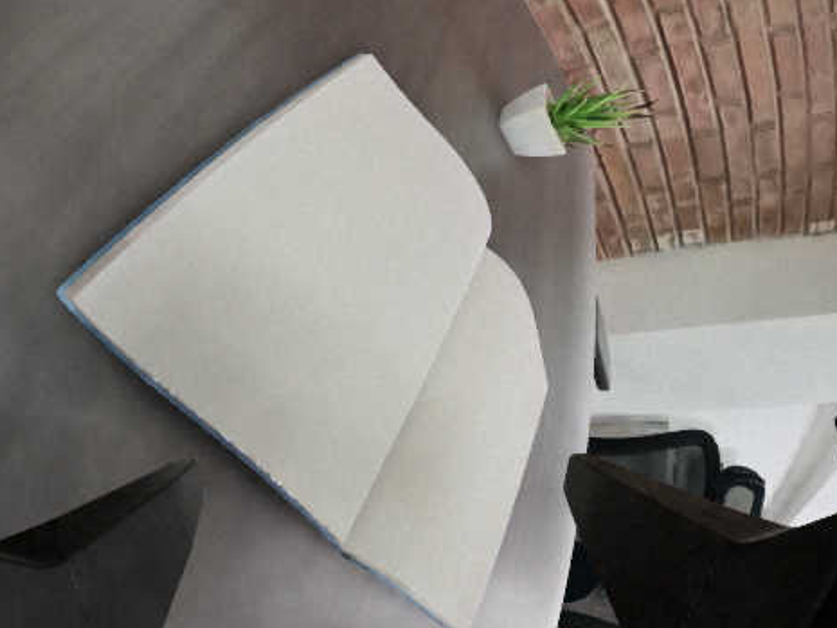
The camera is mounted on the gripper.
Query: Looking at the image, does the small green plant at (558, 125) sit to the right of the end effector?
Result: yes
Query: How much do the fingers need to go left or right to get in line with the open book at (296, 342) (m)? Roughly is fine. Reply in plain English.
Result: The side offset from the fingertips to the open book works out to 0.03 meters to the left.
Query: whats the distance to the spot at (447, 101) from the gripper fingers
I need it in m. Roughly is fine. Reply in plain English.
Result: The Euclidean distance from the gripper fingertips to the spot at (447, 101) is 0.31 meters.
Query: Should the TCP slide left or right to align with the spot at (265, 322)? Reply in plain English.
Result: With the gripper as reference, the spot at (265, 322) sits to the left.
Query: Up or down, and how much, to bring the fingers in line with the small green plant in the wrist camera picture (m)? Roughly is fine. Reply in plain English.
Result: In the end effector frame, the vertical misalignment between the approach axis and the small green plant is 0.15 meters up.
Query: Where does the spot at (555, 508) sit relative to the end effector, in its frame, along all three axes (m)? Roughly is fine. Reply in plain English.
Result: For the tool tip to get to the spot at (555, 508), move it 0.19 meters to the right, 0.20 meters down and 0.27 meters forward.
